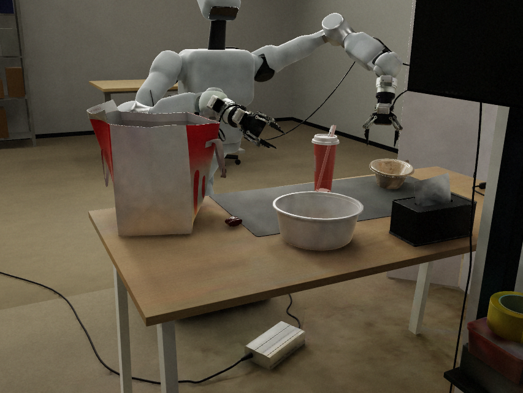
> Confirm or deny: the charger at column 282, row 336 is wider than 0.06 m. (Y/N)
Y.
> hey which is further back, the beige disposable bowl at column 389, row 174 or the charger at column 282, row 336
That would be the charger.
> Camera distance of the tape roll at column 504, row 310? (Unit: metres) Round it.
About 1.1 m.
